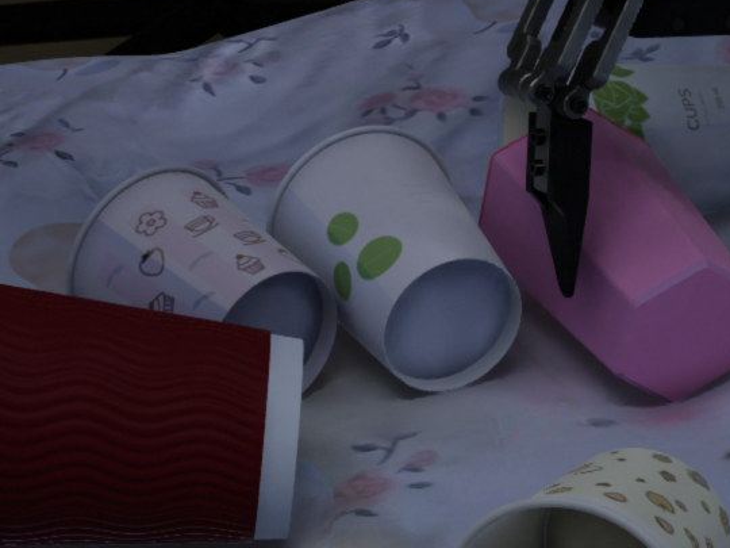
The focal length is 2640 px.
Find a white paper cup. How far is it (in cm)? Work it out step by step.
Location: (461, 310)
Opposite edges: (315, 146), (491, 369)
Size in pixels = √((491 − 315)² + (369 − 146)²) = 284 px
Real size ≈ 10.0 cm
Distance = focal length × real size / size in pixels = 2640 × 10.0 / 284 = 93.0 cm
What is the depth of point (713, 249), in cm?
87.4
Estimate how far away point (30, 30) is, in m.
2.469
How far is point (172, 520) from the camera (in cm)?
78.9
